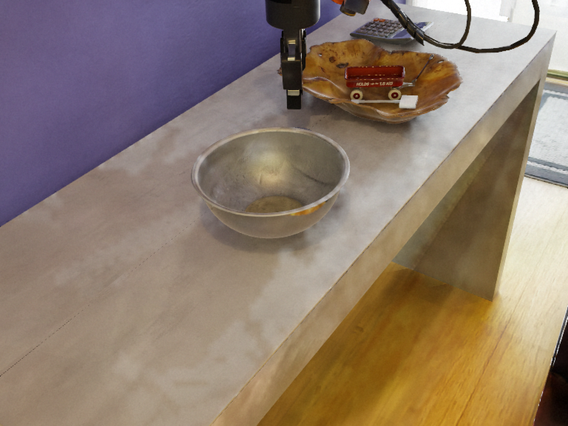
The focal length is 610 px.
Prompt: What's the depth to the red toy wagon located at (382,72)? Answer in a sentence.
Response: In this image, the depth of the red toy wagon located at (382,72) is roughly 41.4 inches.

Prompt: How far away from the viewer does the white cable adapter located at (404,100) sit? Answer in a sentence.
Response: The z-distance from the camera to the white cable adapter located at (404,100) is 39.5 inches.

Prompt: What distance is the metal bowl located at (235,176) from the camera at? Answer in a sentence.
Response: The estimated depth of the metal bowl located at (235,176) from the camera is 33.2 inches.

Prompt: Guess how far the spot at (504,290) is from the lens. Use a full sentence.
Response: The distance from the camera to the spot at (504,290) comes out to 67.7 inches.

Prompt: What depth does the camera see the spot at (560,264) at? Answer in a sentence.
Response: Seen from the camera, the spot at (560,264) lies at a depth of 70.4 inches.

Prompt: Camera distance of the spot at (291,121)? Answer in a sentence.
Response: The distance from the camera to the spot at (291,121) is 40.2 inches.

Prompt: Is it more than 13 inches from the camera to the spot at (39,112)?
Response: yes

